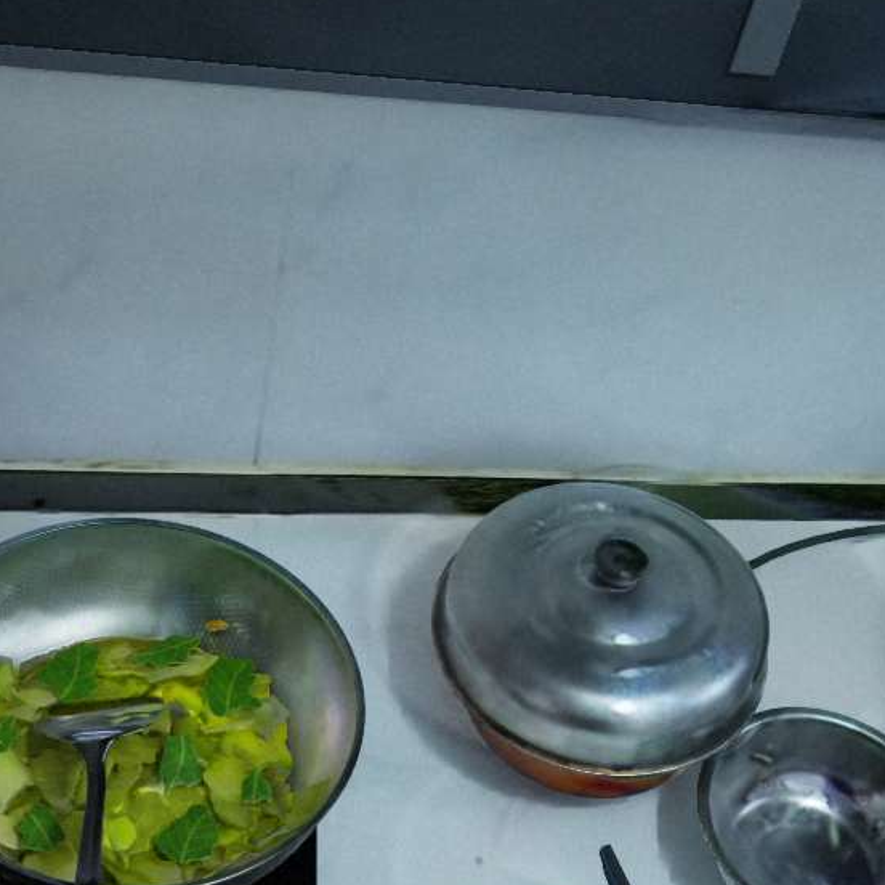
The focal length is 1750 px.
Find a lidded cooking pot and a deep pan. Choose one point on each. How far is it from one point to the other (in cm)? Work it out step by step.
Lidded cooking pot: pixel (547, 603), depth ≈ 129.1 cm
Deep pan: pixel (100, 577), depth ≈ 126.6 cm
Difference across the image ≈ 32.4 cm
Depth difference = 129.1 − 126.6 = 2.5 cm
Straight-line distance = √(difference across the image² + depth difference²) = √(32.4² + 2.5²) = 32.5 cm
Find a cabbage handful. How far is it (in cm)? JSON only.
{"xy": [60, 775], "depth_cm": 116.6}
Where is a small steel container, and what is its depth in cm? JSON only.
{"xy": [826, 820], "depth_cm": 140.6}
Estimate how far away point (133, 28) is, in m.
1.118
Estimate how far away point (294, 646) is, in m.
1.264
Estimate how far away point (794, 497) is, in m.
1.605
